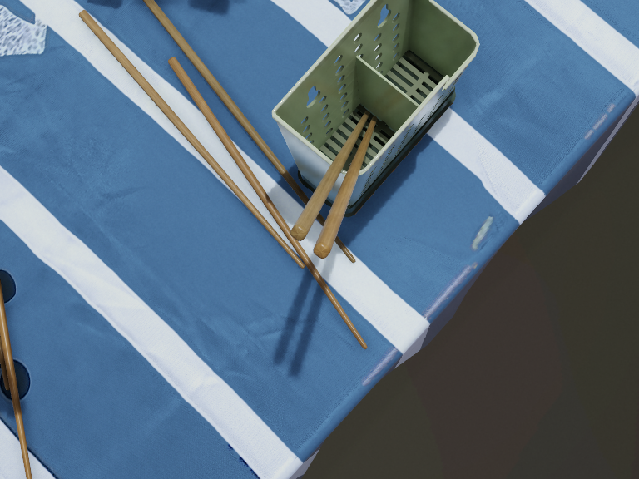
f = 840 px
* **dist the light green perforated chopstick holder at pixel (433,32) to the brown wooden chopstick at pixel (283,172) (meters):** 0.152
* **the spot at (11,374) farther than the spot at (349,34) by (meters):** 0.101
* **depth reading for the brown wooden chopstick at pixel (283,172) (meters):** 0.638
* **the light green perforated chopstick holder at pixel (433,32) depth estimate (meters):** 0.587
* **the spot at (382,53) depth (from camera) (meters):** 0.595
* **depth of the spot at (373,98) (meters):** 0.599
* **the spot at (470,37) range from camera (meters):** 0.555
